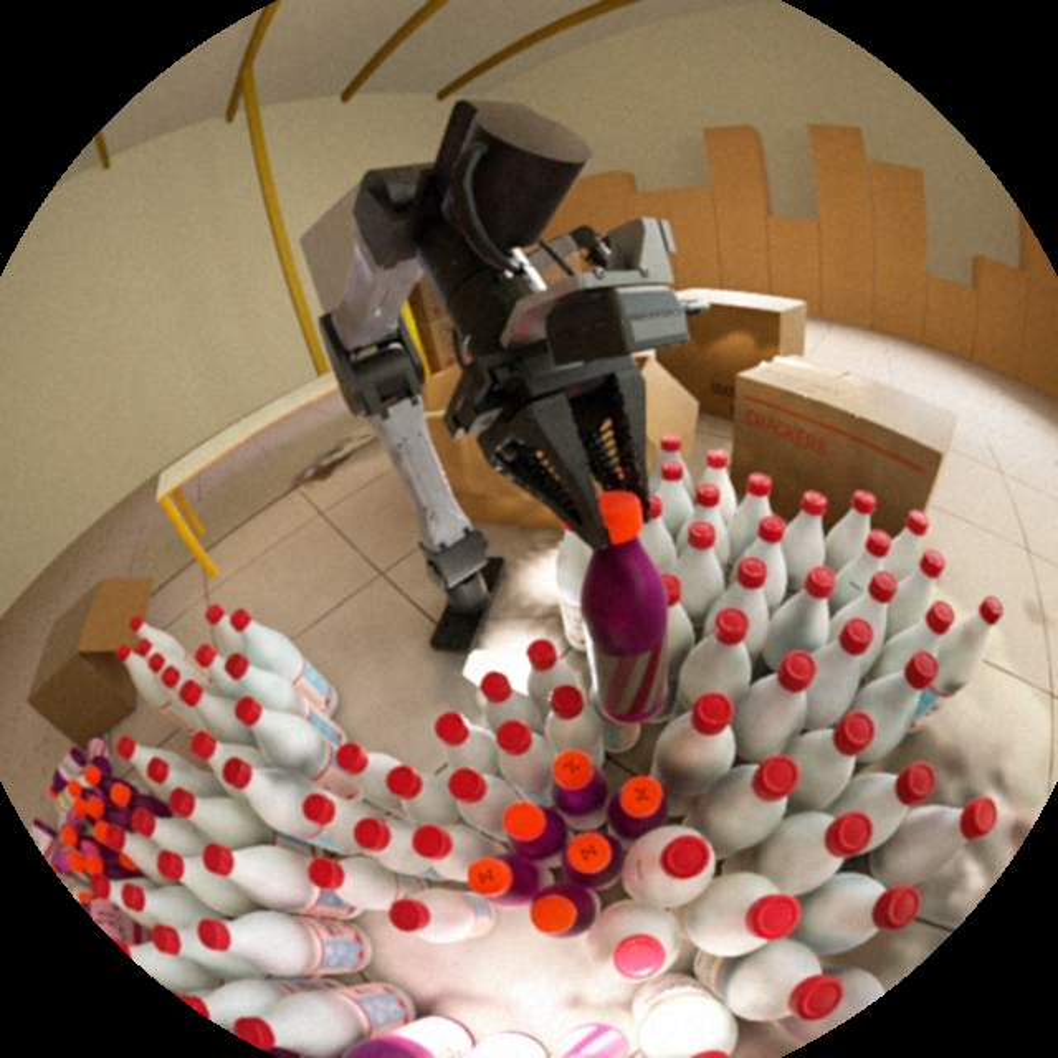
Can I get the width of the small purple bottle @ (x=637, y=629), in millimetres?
50 mm
